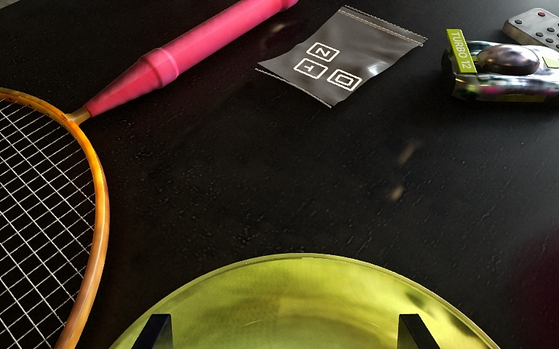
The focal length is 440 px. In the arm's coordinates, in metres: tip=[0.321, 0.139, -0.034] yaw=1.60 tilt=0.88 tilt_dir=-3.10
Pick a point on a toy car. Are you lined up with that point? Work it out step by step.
Toy car: at (538, 68)
Spot straight below the gripper: (284, 342)
Gap right in the picture ≈ 0.177 m
Gap up in the picture ≈ 0.180 m
Picture right, in the arm's axes = (cos(yaw), sin(yaw)) = (cos(1.60), sin(1.60)) = (-0.029, 1.000)
Picture up, in the arm's axes = (-sin(yaw), cos(yaw)) = (-1.000, -0.029)
Move = gap right * picture right + gap up * picture up = 0.177 * (-0.029, 1.000) + 0.180 * (-1.000, -0.029) = (-0.185, 0.172) m
New position = tip + move = (0.321, 0.139) + (-0.185, 0.172) = (0.136, 0.311) m
Distance to move = sqrt((-0.185)^2 + 0.172^2) = 0.253 m
Lined up (within 0.02 m)? 0.253 >= 0.02, so no
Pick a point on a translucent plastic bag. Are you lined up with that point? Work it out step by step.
Translucent plastic bag: at (338, 47)
Spot straight below the gripper: (284, 342)
Gap right in the picture ≈ 0.046 m
Gap up in the picture ≈ 0.235 m
Picture right, in the arm's axes = (cos(yaw), sin(yaw)) = (cos(1.60), sin(1.60)) = (-0.029, 1.000)
Picture up, in the arm's axes = (-sin(yaw), cos(yaw)) = (-1.000, -0.029)
Move = gap right * picture right + gap up * picture up = 0.046 * (-0.029, 1.000) + 0.235 * (-1.000, -0.029) = (-0.236, 0.039) m
New position = tip + move = (0.321, 0.139) + (-0.236, 0.039) = (0.085, 0.178) m
Distance to move = sqrt((-0.236)^2 + 0.039^2) = 0.239 m
Lined up (within 0.02 m)? 0.239 >= 0.02, so no
